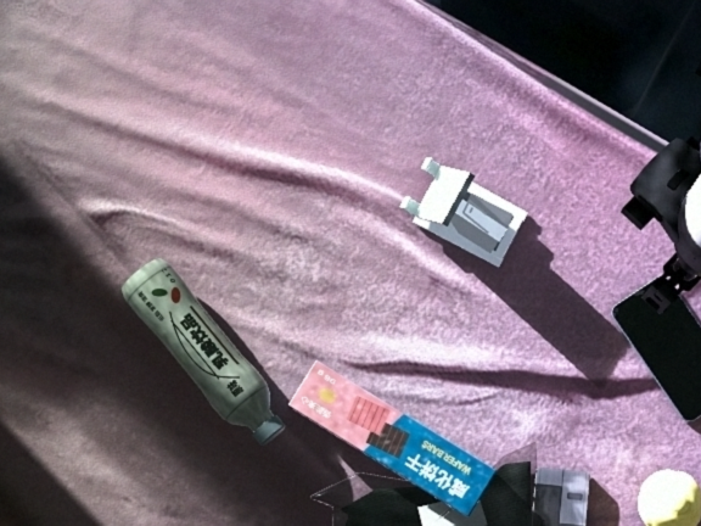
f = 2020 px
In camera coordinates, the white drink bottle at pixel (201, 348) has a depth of 6.9 ft.
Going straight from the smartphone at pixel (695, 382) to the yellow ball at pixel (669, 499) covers 0.5 ft.
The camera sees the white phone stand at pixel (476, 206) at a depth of 7.0 ft.
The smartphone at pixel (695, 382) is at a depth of 7.0 ft.
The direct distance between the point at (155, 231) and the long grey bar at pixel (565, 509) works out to 1.7 ft.
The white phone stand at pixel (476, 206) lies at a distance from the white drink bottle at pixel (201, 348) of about 1.1 ft.
